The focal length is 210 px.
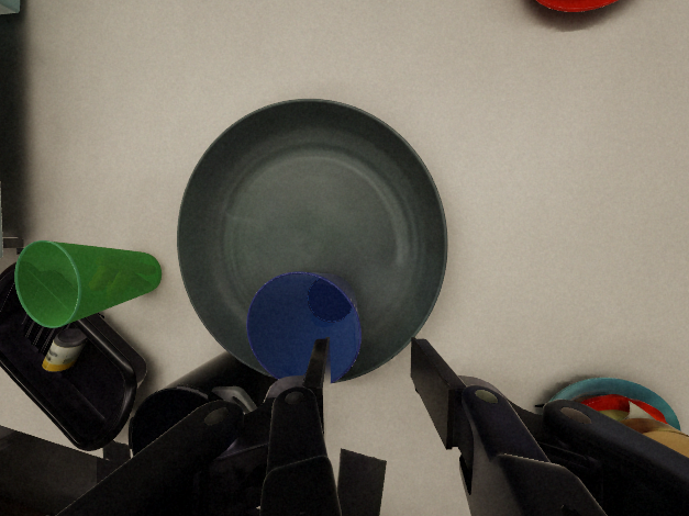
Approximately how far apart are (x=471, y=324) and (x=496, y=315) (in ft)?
0.07

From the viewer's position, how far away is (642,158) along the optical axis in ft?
0.55

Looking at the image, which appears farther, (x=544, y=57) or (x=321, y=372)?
(x=544, y=57)

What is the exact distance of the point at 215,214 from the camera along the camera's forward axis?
0.23 metres

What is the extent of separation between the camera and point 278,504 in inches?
1.25

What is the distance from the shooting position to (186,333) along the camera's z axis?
260 mm

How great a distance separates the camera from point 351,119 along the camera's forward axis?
0.580 feet

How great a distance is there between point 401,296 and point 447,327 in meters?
0.06

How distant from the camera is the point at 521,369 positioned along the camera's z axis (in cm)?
19.5

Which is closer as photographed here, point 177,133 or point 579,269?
point 579,269

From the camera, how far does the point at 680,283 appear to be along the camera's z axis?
0.555ft

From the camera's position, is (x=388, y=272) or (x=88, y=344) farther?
(x=88, y=344)

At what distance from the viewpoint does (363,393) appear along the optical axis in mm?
224

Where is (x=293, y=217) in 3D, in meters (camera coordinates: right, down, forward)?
(-0.052, -0.041, 0.217)

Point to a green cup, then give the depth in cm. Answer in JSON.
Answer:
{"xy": [71, 293], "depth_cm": 22.2}

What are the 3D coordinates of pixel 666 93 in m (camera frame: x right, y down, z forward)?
(0.247, -0.126, 0.163)

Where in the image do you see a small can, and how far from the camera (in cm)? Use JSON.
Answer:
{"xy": [65, 354], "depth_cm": 26.7}

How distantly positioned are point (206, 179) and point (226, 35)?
0.16 meters

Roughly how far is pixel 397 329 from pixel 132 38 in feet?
1.43
